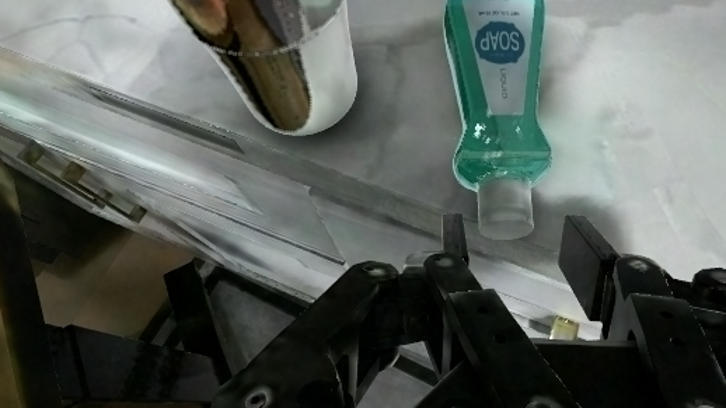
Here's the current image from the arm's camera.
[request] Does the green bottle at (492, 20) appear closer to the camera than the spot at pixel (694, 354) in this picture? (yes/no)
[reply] No.
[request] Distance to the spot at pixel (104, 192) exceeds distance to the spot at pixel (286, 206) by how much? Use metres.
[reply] 0.359 meters.
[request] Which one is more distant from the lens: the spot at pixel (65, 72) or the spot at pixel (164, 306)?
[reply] The spot at pixel (164, 306).
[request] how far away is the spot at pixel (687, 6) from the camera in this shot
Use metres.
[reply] 0.238 meters.
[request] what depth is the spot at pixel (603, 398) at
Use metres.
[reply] 0.073 meters.
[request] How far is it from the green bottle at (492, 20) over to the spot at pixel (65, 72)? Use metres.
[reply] 0.238 meters.
